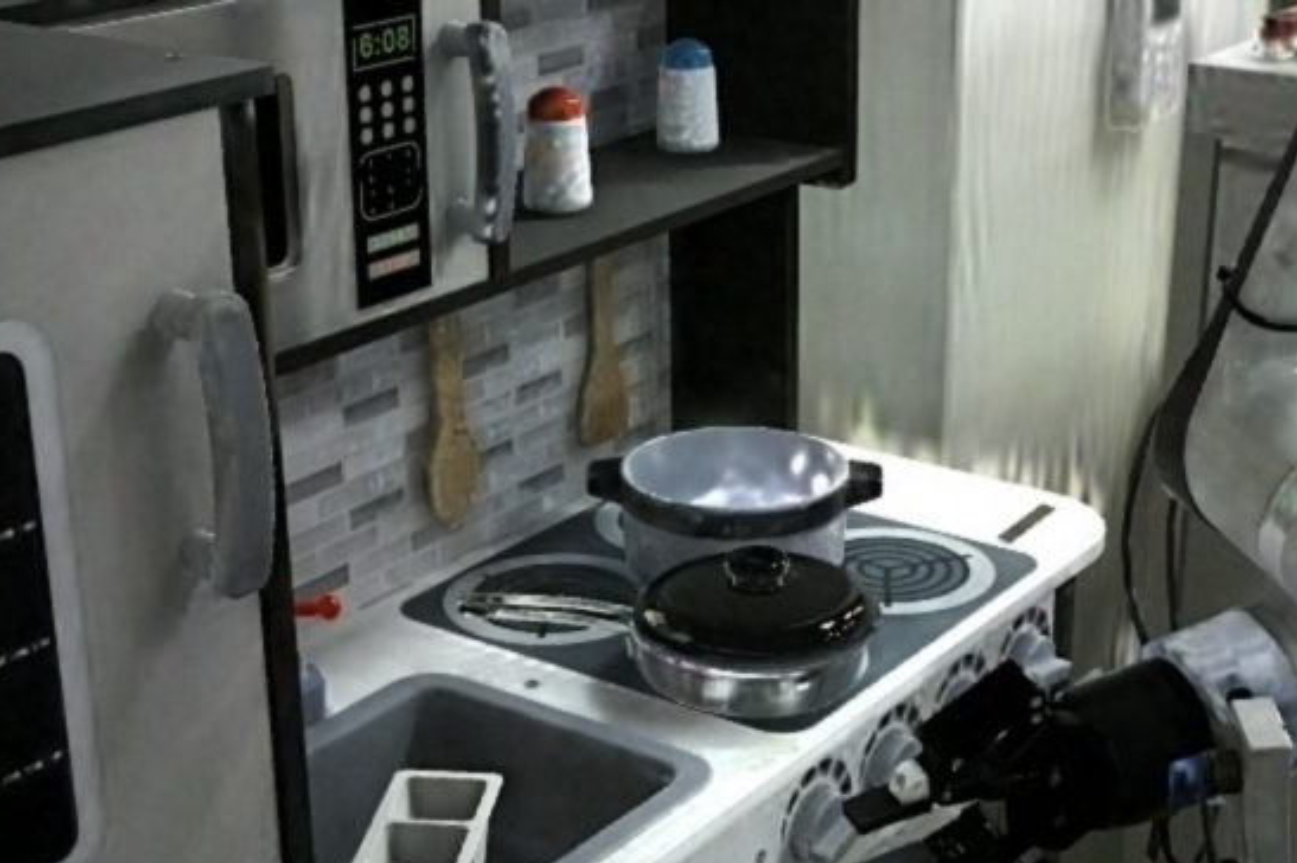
Along the viewing direction, how far away is the black pot lid (cm)? Digits only.
Answer: 111.9
Next: overall length of the black pot lid. Report lengths in cm. Digits only.
Answer: 12.2
camera to the metal pan distance pls
Report lengths in cm. Digits only.
Answer: 109.8
